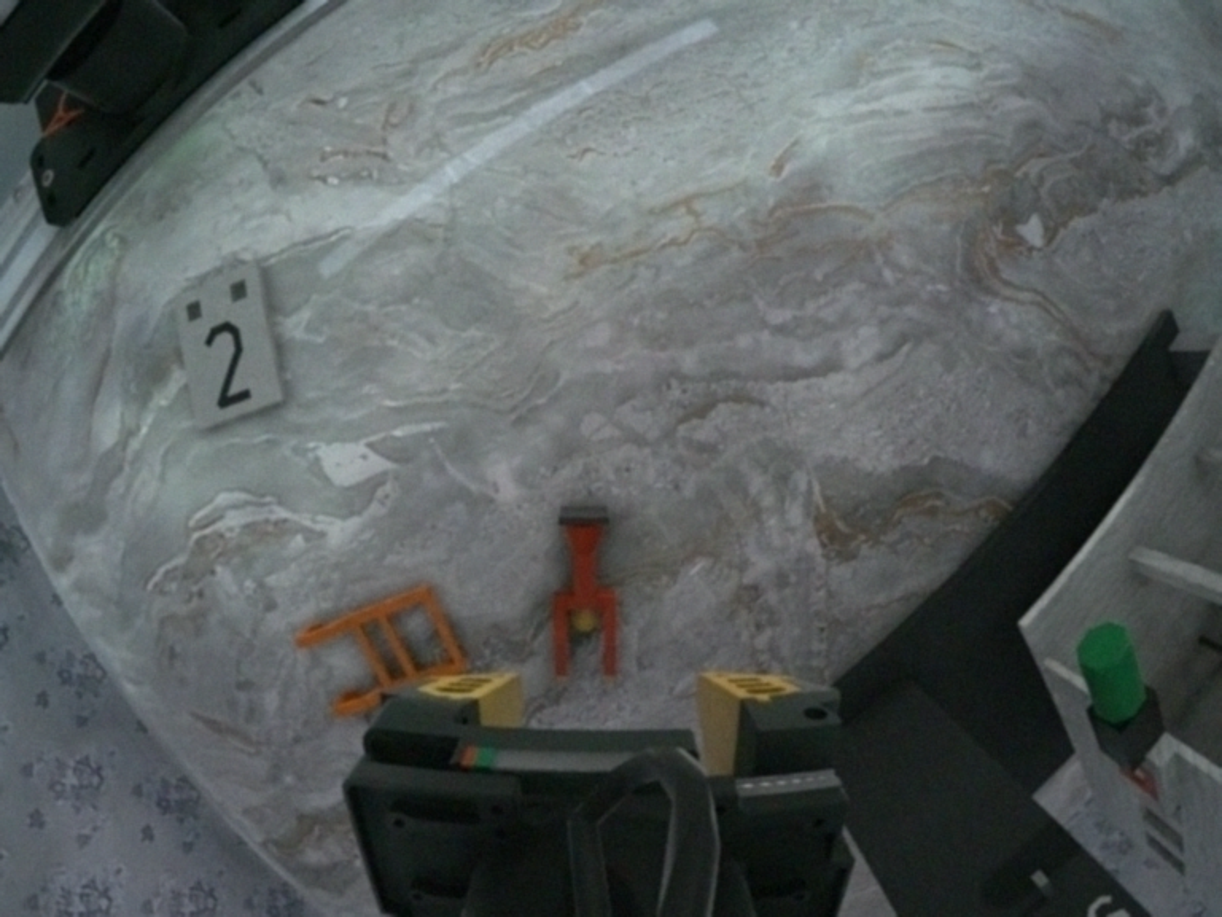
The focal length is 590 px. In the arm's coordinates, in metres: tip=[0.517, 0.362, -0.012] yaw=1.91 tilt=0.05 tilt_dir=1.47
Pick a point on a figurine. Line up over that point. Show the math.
Figurine: at (591, 524)
Going straight down, the gripper lands at: (604, 636)
Gap right in the image ≈ -0.006 m
Gap up in the image ≈ 0.050 m
Image right, in the arm's axes = (cos(yaw), sin(yaw)) = (cos(1.91), sin(1.91)) = (-0.333, 0.943)
Image up, in the arm's axes = (-sin(yaw), cos(yaw)) = (-0.943, -0.333)
Move = gap right · image right + gap up · image up = -0.006 · (-0.333, 0.943) + 0.050 · (-0.943, -0.333) = (-0.045, -0.022) m
New position = tip + move = (0.517, 0.362) + (-0.045, -0.022) = (0.472, 0.340) m
Length of the move = √((-0.045)² + (-0.022)²) = 0.050 m
Lined up before moving (within 0.02 m)? 0.050 ≥ 0.02, so no
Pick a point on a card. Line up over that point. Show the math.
Card: at (244, 336)
Going straight down, the gripper lands at: (604, 636)
Gap right in the image ≈ -0.164 m
Gap up in the image ≈ 0.131 m
Image right, in the arm's axes = (cos(yaw), sin(yaw)) = (cos(1.91), sin(1.91)) = (-0.333, 0.943)
Image up, in the arm's axes = (-sin(yaw), cos(yaw)) = (-0.943, -0.333)
Move = gap right · image right + gap up · image up = -0.164 · (-0.333, 0.943) + 0.131 · (-0.943, -0.333) = (-0.069, -0.198) m
New position = tip + move = (0.517, 0.362) + (-0.069, -0.198) = (0.448, 0.164) m
Length of the move = √((-0.069)² + (-0.198)²) = 0.210 m
Lined up before moving (within 0.02 m)? 0.210 ≥ 0.02, so no
